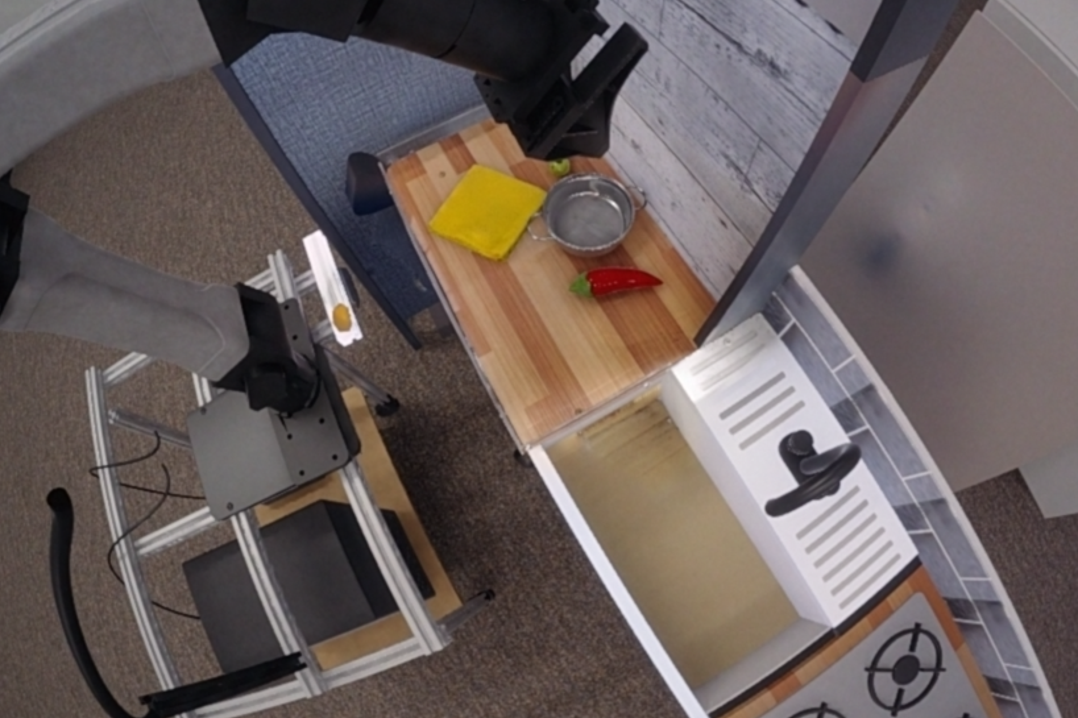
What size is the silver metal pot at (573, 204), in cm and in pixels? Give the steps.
Actual size ≈ 9.8 cm
Edge pixels: (562, 248), (611, 177)
Size in pixels = √((611 − 562)² + (248 − 177)²) = 86 px
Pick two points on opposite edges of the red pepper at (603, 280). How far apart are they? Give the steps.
Actual size ≈ 8.5 cm
Edge pixels: (569, 287), (649, 273)
Size in pixels = √((649 − 569)² + (287 − 273)²) = 81 px
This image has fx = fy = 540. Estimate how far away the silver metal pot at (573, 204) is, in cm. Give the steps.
Distance from the camera = focal length × actual size ÷ size in pixels = 540 × 9.8 ÷ 86 = 61.5 cm
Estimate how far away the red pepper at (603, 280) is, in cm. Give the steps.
Distance from the camera = focal length × actual size ÷ size in pixels = 540 × 8.5 ÷ 81 = 56.7 cm
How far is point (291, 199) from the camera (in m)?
1.297
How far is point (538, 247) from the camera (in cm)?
58.9
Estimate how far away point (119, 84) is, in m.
0.167
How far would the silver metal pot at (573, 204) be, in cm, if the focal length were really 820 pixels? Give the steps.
Distance from the camera = focal length × actual size ÷ size in pixels = 820 × 9.8 ÷ 86 = 93.4 cm
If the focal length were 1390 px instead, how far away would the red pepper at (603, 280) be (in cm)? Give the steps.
Distance from the camera = focal length × actual size ÷ size in pixels = 1390 × 8.5 ÷ 81 = 145.9 cm
